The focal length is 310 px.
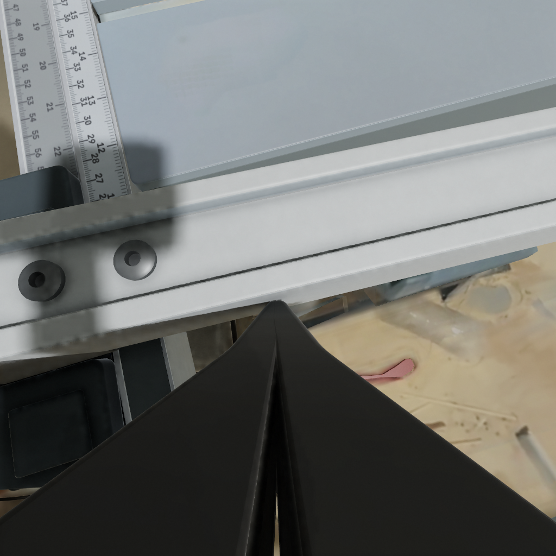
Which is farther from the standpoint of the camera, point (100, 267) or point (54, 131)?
point (54, 131)

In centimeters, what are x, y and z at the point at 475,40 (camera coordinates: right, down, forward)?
(9.5, -11.4, 15.1)

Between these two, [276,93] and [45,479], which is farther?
[276,93]

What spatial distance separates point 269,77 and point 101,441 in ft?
0.54

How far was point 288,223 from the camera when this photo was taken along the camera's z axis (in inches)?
2.88

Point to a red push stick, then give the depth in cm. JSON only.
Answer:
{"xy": [399, 368], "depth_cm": 96.0}

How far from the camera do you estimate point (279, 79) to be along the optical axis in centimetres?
14.5

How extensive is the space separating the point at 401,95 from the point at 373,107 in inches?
0.58

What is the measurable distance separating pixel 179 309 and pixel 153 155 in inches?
3.87

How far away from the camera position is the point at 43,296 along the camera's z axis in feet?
0.22

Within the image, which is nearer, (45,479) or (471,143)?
(471,143)

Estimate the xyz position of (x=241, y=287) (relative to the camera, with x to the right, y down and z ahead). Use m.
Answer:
(-0.007, 0.002, 0.065)

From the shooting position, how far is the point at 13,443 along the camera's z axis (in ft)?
0.36

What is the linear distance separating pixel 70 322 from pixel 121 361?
0.217 ft

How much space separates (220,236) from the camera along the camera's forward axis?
0.07 meters

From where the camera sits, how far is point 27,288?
0.217 feet

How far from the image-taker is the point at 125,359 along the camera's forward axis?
0.12 m

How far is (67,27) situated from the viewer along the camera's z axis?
0.510 ft
